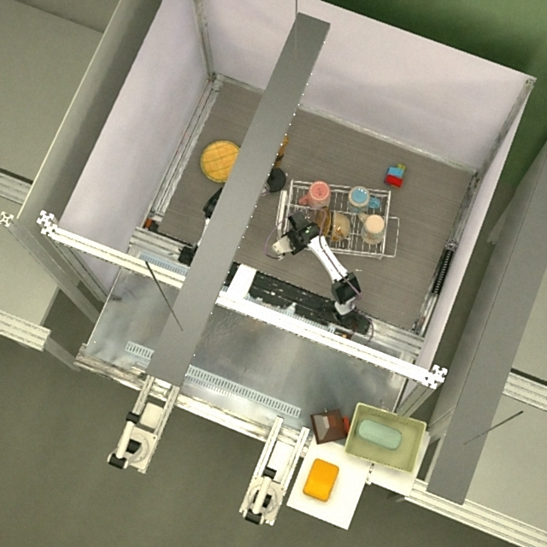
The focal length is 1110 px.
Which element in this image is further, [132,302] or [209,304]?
[132,302]

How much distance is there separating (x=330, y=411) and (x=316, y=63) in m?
1.325

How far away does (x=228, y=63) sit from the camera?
14.848 feet

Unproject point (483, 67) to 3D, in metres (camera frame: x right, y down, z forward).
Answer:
(0.697, -0.685, 3.681)

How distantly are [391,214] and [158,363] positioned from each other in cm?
217.6

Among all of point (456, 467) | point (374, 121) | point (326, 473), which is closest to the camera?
point (456, 467)

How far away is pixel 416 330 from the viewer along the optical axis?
4.416m

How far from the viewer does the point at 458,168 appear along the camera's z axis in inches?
179.10

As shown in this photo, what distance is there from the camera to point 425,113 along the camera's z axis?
422.5 cm

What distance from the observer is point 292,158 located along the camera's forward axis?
14.912ft

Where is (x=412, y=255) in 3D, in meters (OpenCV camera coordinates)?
(0.557, -0.074, 4.443)

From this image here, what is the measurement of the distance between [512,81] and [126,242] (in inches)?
65.14

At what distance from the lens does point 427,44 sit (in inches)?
144.87

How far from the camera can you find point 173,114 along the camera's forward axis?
173.66 inches

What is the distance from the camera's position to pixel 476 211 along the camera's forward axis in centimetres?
410.7

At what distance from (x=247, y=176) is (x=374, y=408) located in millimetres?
1836

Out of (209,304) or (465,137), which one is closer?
(209,304)
